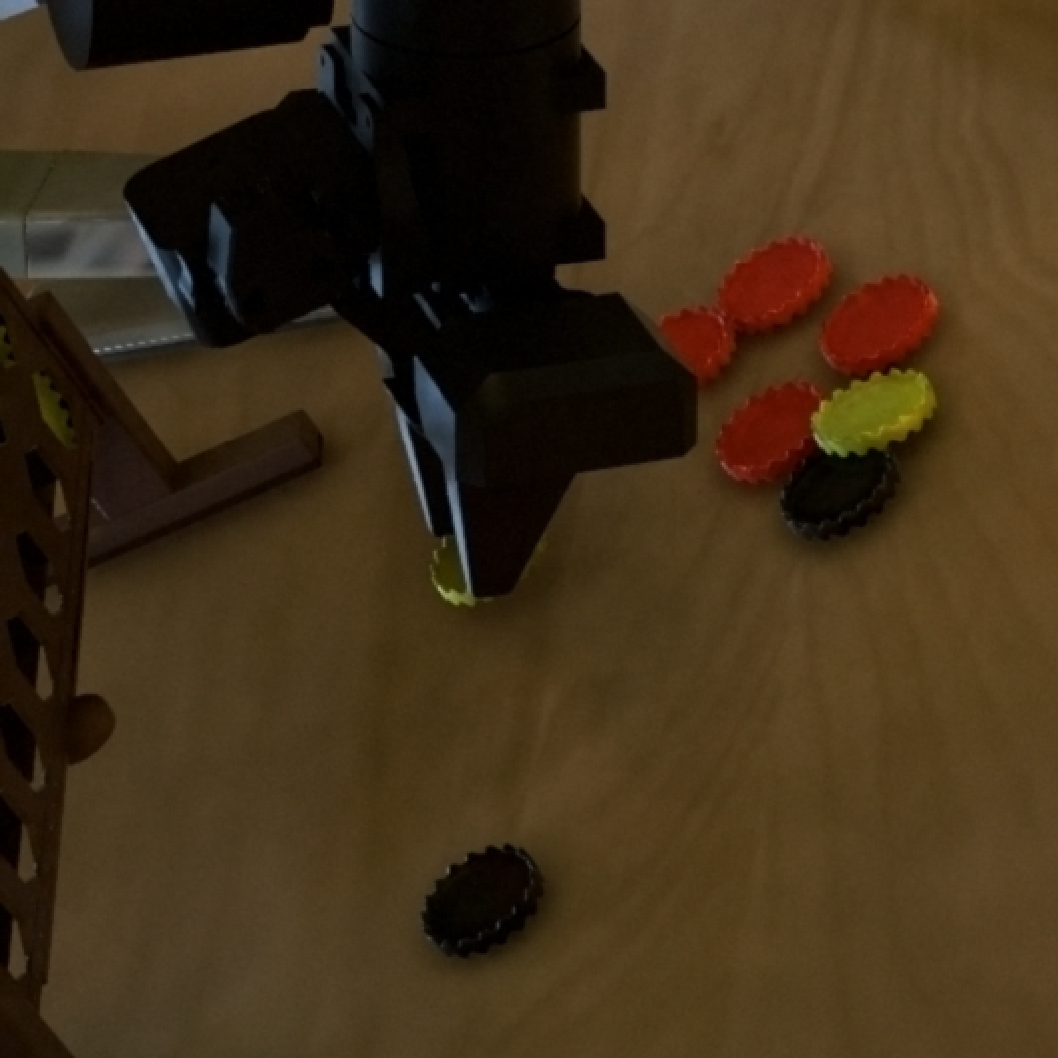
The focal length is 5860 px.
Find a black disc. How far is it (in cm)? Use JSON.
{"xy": [474, 915], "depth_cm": 143.2}
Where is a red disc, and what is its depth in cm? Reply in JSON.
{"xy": [772, 422], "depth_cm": 152.1}
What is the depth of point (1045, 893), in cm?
134.4
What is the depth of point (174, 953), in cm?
148.9
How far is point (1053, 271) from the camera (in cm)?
151.8
